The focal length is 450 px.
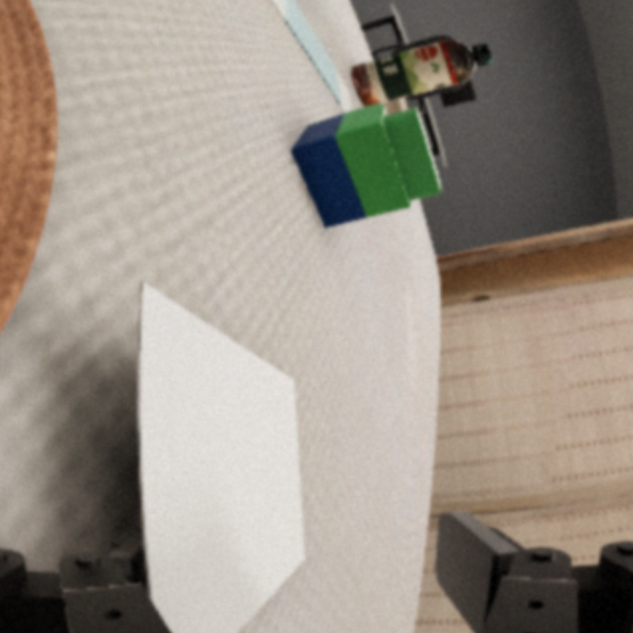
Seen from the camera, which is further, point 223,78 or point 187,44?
point 223,78

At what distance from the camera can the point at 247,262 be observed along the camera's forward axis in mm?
206

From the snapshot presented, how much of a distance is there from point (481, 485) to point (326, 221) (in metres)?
0.800

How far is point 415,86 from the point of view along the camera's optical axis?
0.536 metres

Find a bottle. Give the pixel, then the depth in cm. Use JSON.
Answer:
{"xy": [433, 72], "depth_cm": 51.5}

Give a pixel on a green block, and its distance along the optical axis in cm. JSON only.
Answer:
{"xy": [370, 155], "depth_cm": 27.6}

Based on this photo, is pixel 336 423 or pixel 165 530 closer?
pixel 165 530

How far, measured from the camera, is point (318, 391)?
0.256 metres

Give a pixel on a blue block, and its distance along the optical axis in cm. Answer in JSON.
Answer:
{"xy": [326, 151], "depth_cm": 28.0}

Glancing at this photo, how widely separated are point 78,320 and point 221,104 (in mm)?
147

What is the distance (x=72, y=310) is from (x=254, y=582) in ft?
0.338

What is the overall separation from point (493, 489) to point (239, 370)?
35.65 inches

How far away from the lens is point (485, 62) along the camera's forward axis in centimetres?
50.7

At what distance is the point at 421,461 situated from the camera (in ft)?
1.666

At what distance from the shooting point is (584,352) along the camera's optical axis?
0.912 meters

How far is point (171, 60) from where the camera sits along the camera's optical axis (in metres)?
0.172

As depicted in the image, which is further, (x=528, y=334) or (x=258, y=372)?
(x=528, y=334)

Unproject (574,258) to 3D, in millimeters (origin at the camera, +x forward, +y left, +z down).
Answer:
(1240, -808, -190)

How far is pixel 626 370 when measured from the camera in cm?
84.9

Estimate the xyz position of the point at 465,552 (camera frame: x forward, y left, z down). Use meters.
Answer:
(0.092, -0.036, 0.056)
